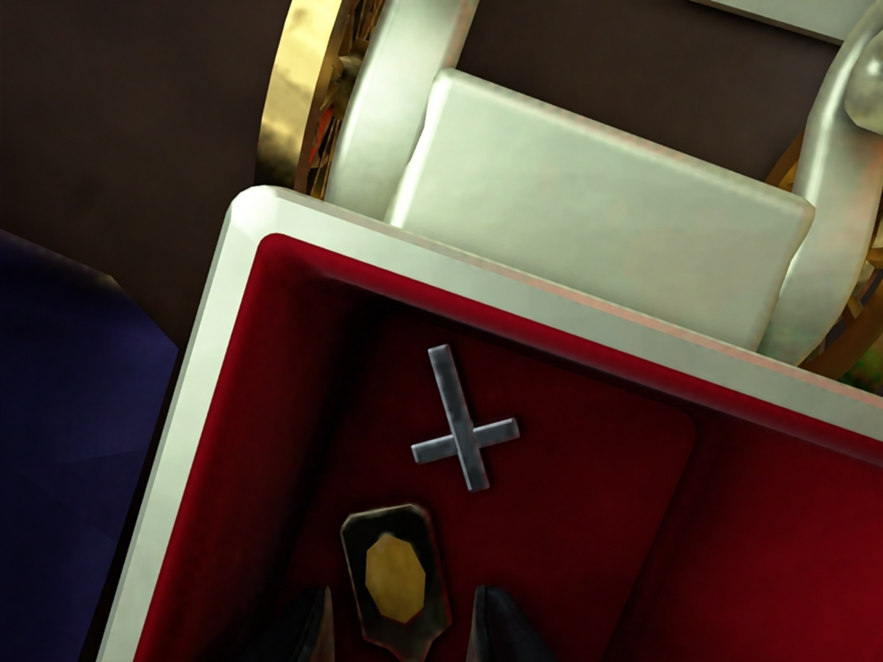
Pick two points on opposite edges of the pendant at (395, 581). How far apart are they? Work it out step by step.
Actual size ≈ 1.2 cm
Endpoints: (352, 591), (442, 572)
Size in pixels = sqrt((442 - 352)^2 + (591 - 572)^2) = 92 px
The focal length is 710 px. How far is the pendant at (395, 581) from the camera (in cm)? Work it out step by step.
Depth = focal length * actual size / size in pixels = 710 * 1.2 / 92 = 9.3 cm
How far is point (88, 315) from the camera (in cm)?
8.8
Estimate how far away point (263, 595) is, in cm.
9.4
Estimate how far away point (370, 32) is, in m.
0.112
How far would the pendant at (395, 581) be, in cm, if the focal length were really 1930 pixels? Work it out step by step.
Depth = focal length * actual size / size in pixels = 1930 * 1.2 / 92 = 25.2 cm
